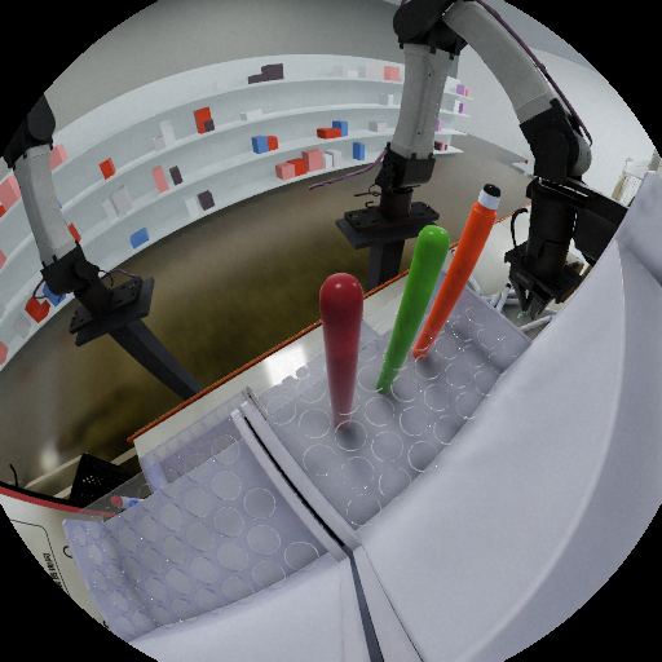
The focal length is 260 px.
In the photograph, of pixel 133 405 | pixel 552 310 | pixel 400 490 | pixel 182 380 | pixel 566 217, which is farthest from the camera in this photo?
pixel 133 405

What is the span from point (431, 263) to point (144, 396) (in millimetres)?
1687

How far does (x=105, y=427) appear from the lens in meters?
1.089

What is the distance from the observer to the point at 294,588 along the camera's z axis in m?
0.064

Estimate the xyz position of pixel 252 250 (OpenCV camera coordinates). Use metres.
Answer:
(-0.633, -0.654, 1.947)

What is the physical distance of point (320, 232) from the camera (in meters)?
2.057

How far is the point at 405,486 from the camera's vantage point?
0.116m

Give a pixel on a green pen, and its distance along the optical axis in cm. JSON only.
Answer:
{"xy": [398, 347], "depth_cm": 10.3}

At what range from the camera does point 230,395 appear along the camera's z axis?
302 millimetres

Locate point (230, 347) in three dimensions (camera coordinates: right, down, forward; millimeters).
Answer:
(-585, 94, 1422)

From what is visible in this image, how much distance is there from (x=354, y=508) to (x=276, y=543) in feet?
0.152

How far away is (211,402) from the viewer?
29.5 cm

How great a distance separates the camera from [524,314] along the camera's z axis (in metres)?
0.354

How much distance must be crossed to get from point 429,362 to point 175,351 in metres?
1.634

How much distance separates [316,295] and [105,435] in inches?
65.59

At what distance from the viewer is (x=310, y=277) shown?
173.3cm

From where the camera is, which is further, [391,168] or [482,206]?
[391,168]

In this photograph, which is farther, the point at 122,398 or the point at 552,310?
the point at 122,398
